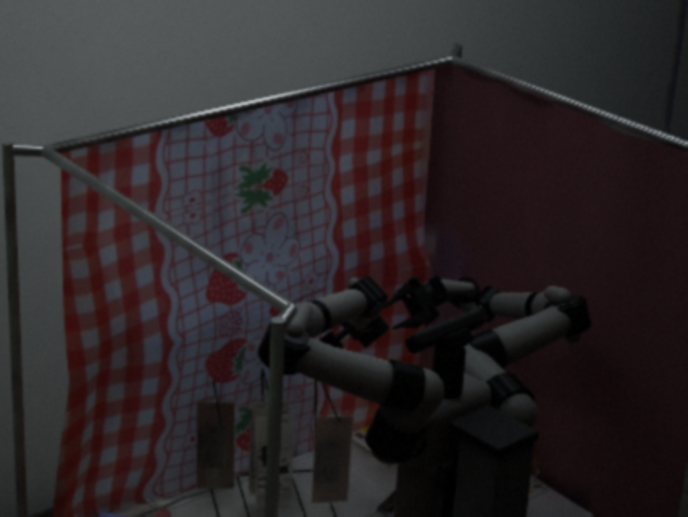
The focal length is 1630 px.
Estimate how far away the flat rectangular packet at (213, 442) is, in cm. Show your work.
Actual size ≈ 8.7 cm
Endpoints: (195, 442), (235, 442)
Size in pixels = 235 − 195 = 40 px
Distance = focal length × actual size ÷ size in pixels = 1630 × 8.7 ÷ 40 = 354.5 cm
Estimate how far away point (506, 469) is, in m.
2.968
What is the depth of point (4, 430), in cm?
456.8
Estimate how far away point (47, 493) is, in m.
4.750
